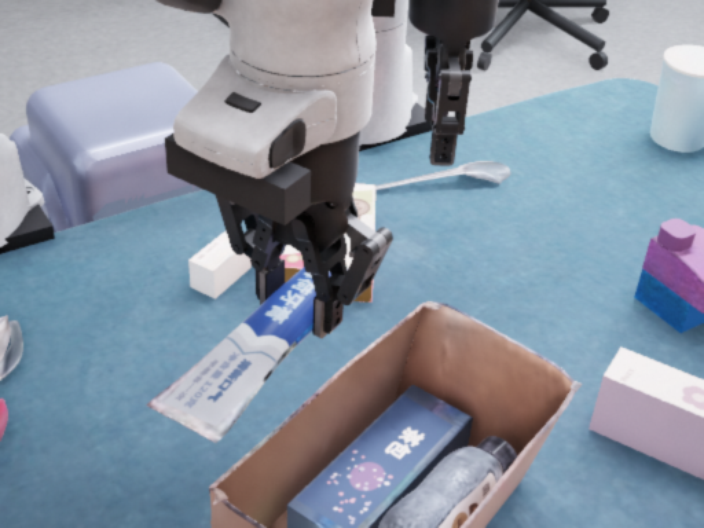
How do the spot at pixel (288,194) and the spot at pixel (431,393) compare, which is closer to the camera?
spot at pixel (288,194)

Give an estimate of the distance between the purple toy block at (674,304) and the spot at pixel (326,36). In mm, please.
559

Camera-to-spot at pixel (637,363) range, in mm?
849

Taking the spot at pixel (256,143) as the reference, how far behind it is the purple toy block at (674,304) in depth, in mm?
427

